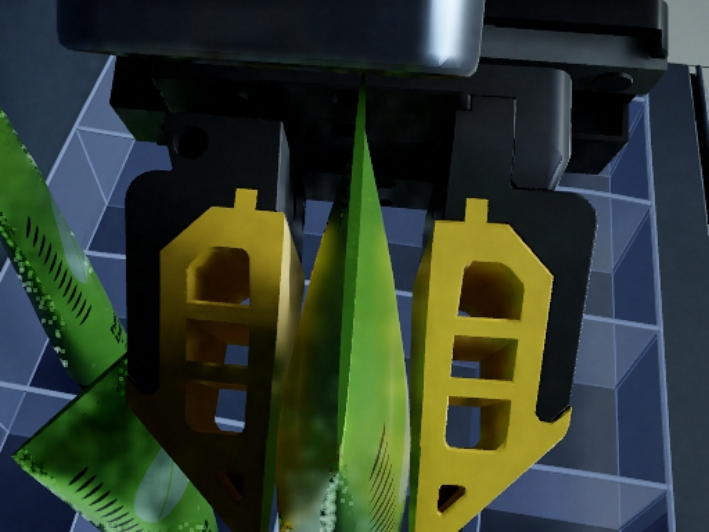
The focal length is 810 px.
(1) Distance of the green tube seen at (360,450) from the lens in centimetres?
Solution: About 8.3 centimeters.
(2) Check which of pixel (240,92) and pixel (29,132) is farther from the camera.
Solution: Pixel (29,132).
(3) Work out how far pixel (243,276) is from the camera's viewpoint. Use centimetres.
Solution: About 16.1 centimeters.
